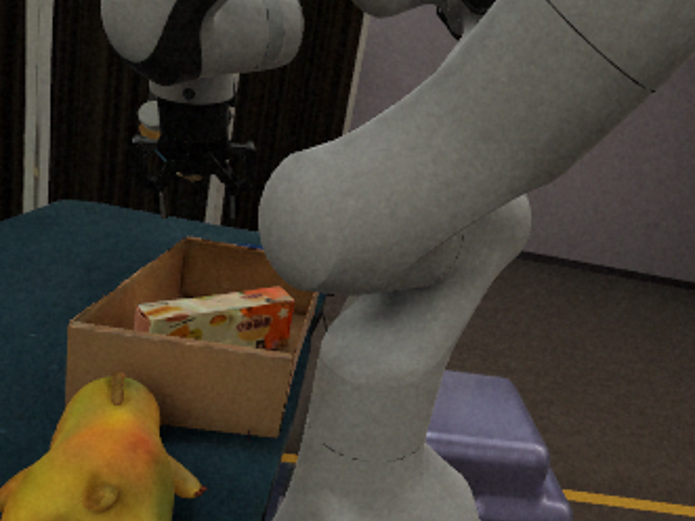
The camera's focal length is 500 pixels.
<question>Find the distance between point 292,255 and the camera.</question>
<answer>32 centimetres</answer>
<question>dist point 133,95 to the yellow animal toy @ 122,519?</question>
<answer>147 centimetres</answer>
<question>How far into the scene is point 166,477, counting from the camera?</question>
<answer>50 centimetres</answer>
